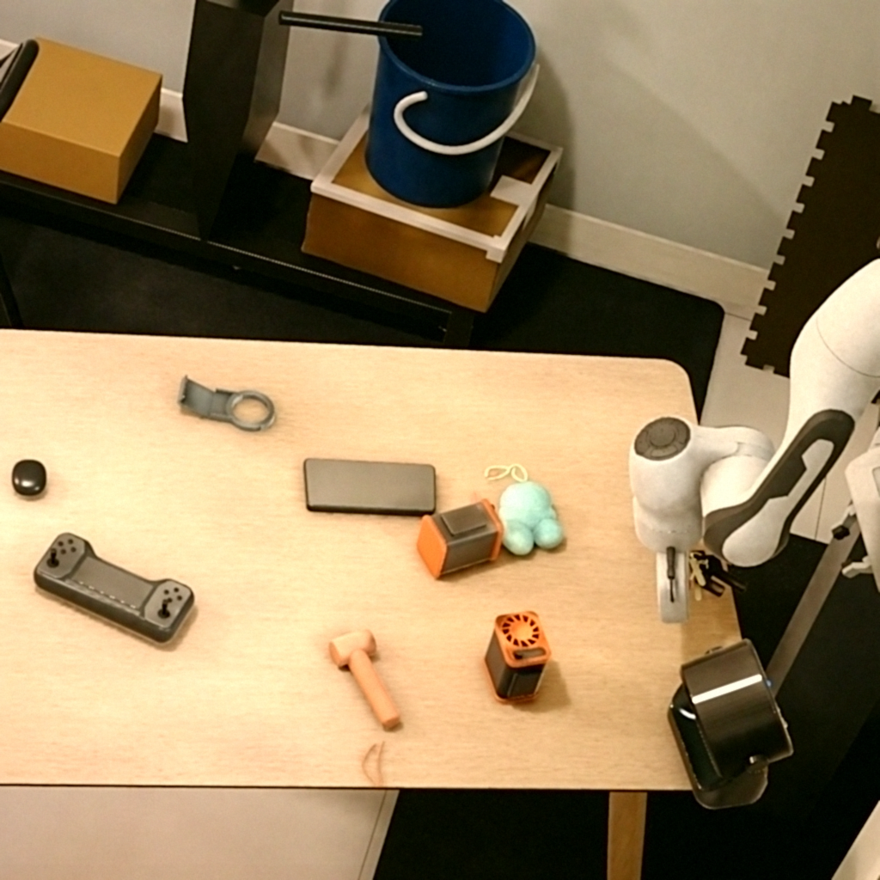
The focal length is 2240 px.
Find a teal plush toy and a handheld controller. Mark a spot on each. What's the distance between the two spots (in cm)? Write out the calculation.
Teal plush toy: pixel (526, 503), depth ~ 295.6 cm
Handheld controller: pixel (78, 572), depth ~ 277.1 cm
Offset across the image ~ 56.7 cm
Depth offset = 295.6 - 277.1 = 18.5 cm
Straight-line distance = sqrt(offset across the image**2 + depth offset**2) = sqrt(56.7**2 + 18.5**2) = 59.6 cm
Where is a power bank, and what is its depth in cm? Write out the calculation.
Pixel: (365, 481)
Edge pixels: (303, 484), (435, 491)
Span in pixels = sqrt((435 - 303)**2 + (491 - 484)**2) = 132 px
Real span ~ 17.6 cm
Distance from the camera = focal length * real span / span in pixels = 2240 * 17.6 / 132 = 298.7 cm
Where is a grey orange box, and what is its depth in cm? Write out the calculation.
Pixel: (463, 528)
Edge pixels: (417, 550), (502, 524)
Span in pixels = sqrt((502 - 417)**2 + (550 - 524)**2) = 89 px
Real span ~ 12.0 cm
Distance from the camera = focal length * real span / span in pixels = 2240 * 12.0 / 89 = 302.0 cm
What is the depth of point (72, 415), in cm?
297.7
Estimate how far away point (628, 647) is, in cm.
288.9
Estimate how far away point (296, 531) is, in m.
2.918
